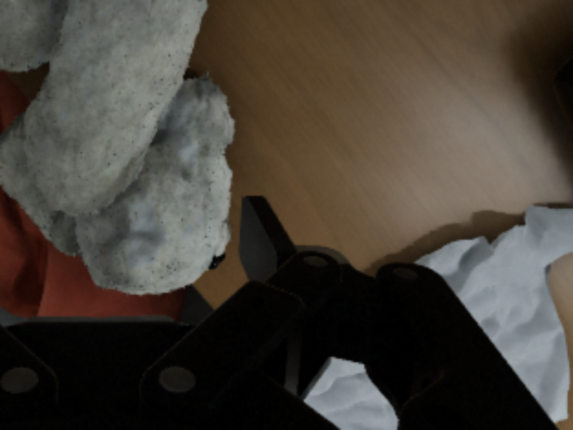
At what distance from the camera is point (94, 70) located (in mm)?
201

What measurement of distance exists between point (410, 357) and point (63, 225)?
178 mm

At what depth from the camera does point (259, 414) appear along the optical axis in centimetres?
10.6

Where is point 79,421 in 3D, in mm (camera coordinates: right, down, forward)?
(-22, 21, 62)

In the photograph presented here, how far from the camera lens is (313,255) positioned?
152 millimetres

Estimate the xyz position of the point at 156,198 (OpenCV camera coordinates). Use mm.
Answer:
(-57, -7, 242)

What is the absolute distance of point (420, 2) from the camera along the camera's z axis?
30.1 centimetres

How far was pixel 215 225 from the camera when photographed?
0.869ft

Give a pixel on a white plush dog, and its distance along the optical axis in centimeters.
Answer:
(141, 205), 24.1 centimeters

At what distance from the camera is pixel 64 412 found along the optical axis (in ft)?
0.32

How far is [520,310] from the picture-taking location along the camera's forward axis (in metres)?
0.39

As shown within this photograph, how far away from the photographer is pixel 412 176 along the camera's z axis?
0.34 metres
